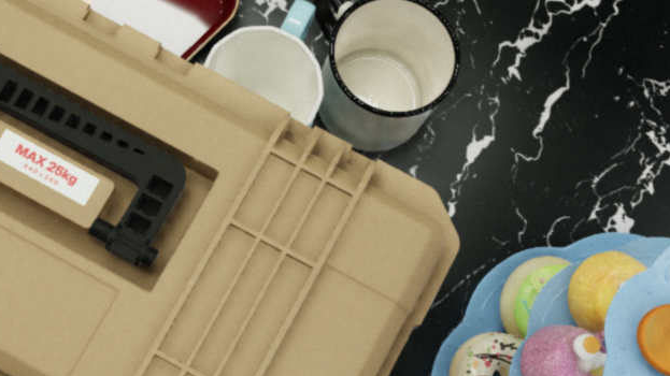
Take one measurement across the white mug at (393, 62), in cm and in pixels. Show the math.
Real span: about 10.0 cm
Endpoints: (322, 66), (461, 59)
Span in the image = sqrt((461 - 322)^2 + (66 - 59)^2) = 139 px
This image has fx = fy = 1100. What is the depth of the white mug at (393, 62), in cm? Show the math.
Depth = focal length * real span / span in the image = 1100 * 10.0 / 139 = 79.1 cm
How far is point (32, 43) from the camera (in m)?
0.614
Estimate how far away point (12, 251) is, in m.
0.591
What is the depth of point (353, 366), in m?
0.588
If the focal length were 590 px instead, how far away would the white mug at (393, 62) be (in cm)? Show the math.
Depth = focal length * real span / span in the image = 590 * 10.0 / 139 = 42.4 cm
